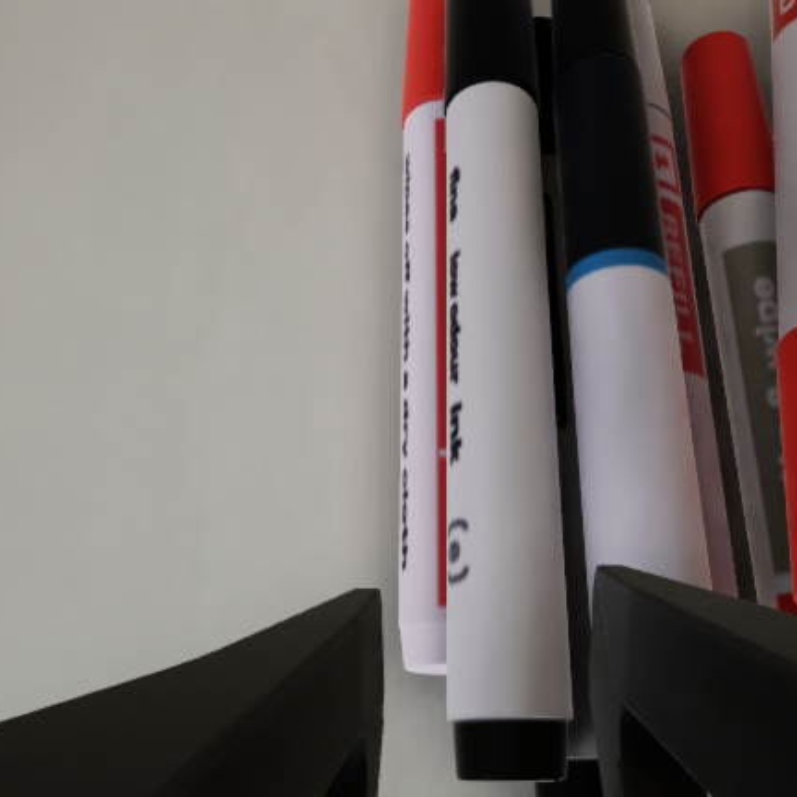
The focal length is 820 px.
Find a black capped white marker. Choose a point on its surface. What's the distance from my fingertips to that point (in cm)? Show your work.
Where the fingertips would meet: at (485, 640), depth ~ 8.1 cm
Black capped white marker: at (502, 469), depth ~ 10.7 cm
Ahead = object depth - fingertip depth = 10.7 - 8.1 = 2.6 cm
Right of the fingertips ~ 0.3 cm
Down from the fingertips ~ -1.5 cm
Total distance = sqrt(ahead**2 + right**2 + down**2) = sqrt(2.6**2 + 0.3**2 + (-1.5)**2) = 3.0 cm
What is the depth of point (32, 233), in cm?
15.7
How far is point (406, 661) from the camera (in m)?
0.114
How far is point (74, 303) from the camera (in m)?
0.151
